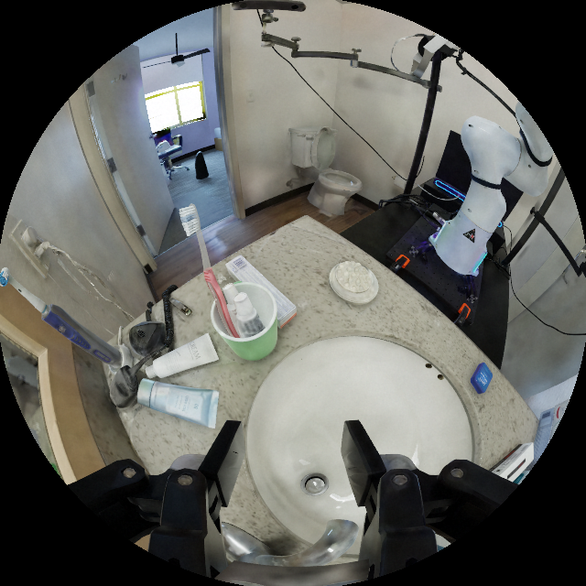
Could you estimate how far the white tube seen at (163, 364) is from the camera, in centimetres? 23.1 centimetres
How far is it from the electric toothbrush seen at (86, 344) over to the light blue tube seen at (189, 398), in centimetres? 16.2 centimetres
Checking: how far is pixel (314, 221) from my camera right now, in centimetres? 46.3 centimetres
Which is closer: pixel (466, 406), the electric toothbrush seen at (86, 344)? The electric toothbrush seen at (86, 344)
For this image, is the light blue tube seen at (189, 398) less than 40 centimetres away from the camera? Yes
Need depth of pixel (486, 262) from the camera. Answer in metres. 0.537 metres
